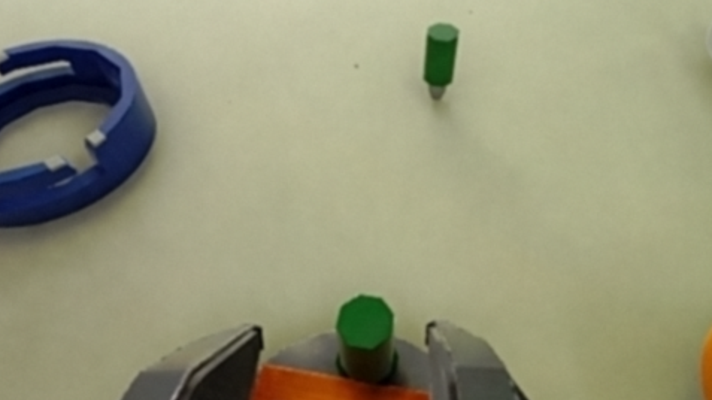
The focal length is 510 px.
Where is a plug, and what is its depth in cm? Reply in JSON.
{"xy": [357, 323], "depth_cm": 9.9}
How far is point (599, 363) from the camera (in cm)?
13.0
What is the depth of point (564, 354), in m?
0.132
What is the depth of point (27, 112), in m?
0.190
